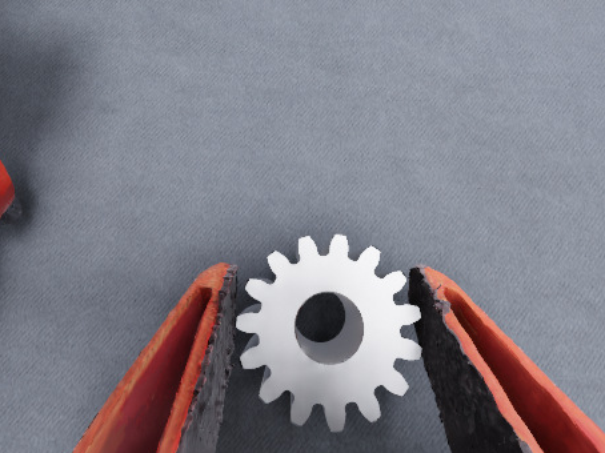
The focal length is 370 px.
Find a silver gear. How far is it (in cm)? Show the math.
Position in the image: (305, 368)
Endpoints: (263, 402), (386, 272)
Size in the image = sqrt((386 - 263)^2 + (402 - 272)^2) = 179 px
True size: about 4.0 cm
Depth = focal length * true size / size in the image = 370 * 4.0 / 179 = 8.3 cm
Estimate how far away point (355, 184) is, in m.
0.13
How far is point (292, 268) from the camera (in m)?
0.09
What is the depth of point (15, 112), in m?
0.14
